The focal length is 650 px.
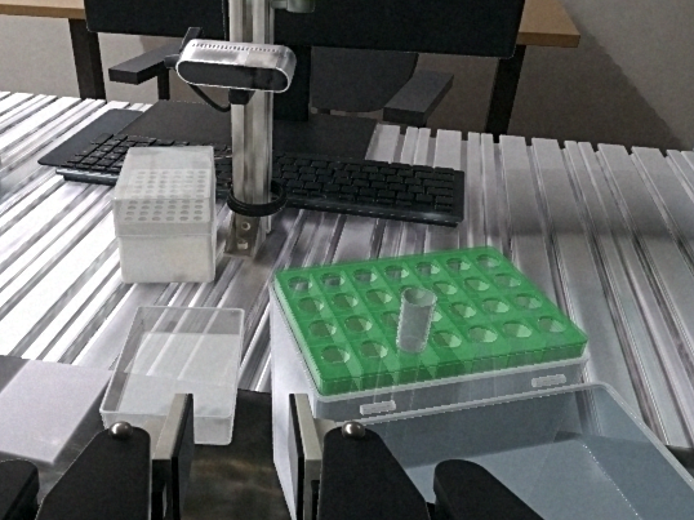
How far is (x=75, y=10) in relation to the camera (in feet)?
5.388

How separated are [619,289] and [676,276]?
6.3 cm

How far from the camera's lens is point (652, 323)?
0.553m

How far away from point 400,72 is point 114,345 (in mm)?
1148

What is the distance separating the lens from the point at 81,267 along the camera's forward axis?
0.557 m

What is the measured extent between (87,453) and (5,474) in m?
0.015

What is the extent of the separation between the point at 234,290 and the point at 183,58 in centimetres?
18.9

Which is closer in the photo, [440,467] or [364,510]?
[364,510]

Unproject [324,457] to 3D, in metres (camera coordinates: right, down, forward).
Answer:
(-0.005, 0.038, 0.123)

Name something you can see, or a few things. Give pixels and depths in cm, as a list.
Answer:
- keyboard (404, 183): 71.1 cm
- white pipette tip box (168, 192): 51.4 cm

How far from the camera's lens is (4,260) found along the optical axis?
558 millimetres

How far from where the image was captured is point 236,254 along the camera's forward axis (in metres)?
0.589

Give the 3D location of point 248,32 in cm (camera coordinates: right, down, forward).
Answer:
(-8.3, -18.4, 53.4)

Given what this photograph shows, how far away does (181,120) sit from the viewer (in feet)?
2.848

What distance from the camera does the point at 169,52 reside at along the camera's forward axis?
4.678 ft

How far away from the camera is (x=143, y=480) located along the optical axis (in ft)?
0.358
